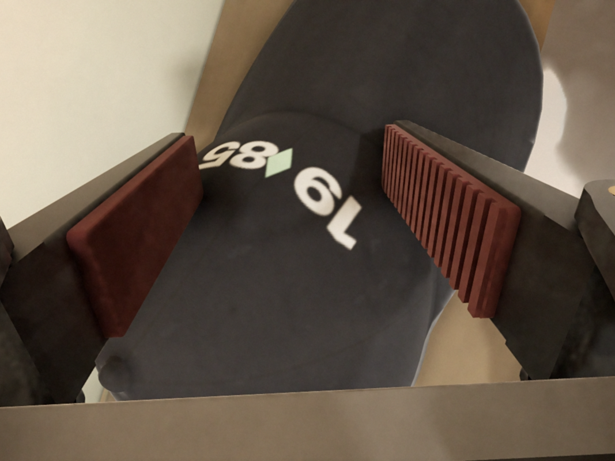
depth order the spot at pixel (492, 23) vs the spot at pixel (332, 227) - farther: the spot at pixel (492, 23)
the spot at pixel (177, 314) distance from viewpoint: 104 mm
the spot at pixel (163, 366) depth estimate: 102 mm
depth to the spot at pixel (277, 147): 125 mm
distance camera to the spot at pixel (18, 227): 51 mm
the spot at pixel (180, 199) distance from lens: 96 mm
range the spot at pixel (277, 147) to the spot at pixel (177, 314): 65 mm
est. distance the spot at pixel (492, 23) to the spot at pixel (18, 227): 156 mm
